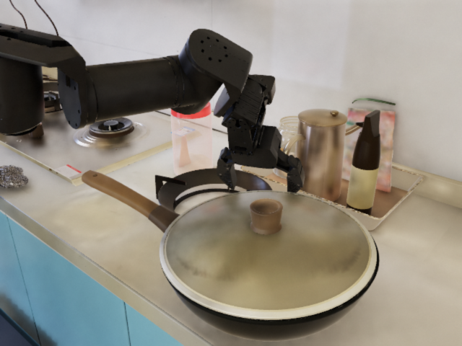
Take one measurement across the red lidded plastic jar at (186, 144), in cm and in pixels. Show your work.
Physical span ≈ 9.6 cm
Edges: (172, 145), (212, 143)
Apparent span = sqrt((212 - 172)^2 + (145 - 143)^2) = 40 px
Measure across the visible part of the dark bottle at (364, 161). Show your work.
Physical span ≈ 5.3 cm
Edges: (352, 160), (379, 163)
Apparent span = sqrt((379 - 352)^2 + (163 - 160)^2) = 27 px
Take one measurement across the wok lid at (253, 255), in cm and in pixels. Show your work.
Physical span ≈ 31.4 cm
Edges: (159, 255), (376, 255)
Apparent span = 376 - 159 = 217 px
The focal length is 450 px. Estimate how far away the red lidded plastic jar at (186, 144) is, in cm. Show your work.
Depth = focal length * physical span / apparent span = 450 * 9.6 / 40 = 108.0 cm
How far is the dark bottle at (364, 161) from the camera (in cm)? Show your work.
Depth = focal length * physical span / apparent span = 450 * 5.3 / 27 = 88.3 cm
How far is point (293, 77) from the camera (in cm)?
117.9
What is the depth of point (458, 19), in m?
0.885
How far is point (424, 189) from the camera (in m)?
1.030
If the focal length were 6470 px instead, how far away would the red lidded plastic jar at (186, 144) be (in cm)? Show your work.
Depth = focal length * physical span / apparent span = 6470 * 9.6 / 40 = 1552.8 cm
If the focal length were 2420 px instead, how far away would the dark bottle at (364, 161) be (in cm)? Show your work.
Depth = focal length * physical span / apparent span = 2420 * 5.3 / 27 = 475.0 cm
